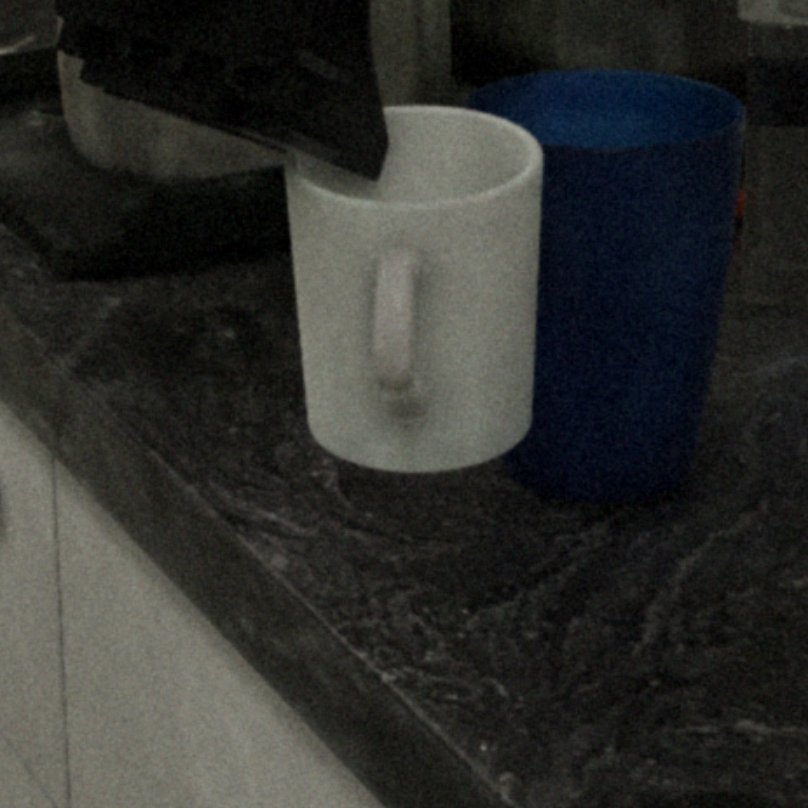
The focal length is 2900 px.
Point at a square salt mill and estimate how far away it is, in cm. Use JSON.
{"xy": [800, 114], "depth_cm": 102.6}
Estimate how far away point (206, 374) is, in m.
1.000
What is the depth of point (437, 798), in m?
0.764
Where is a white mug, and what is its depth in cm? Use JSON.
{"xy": [435, 320], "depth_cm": 78.7}
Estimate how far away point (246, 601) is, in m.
0.875
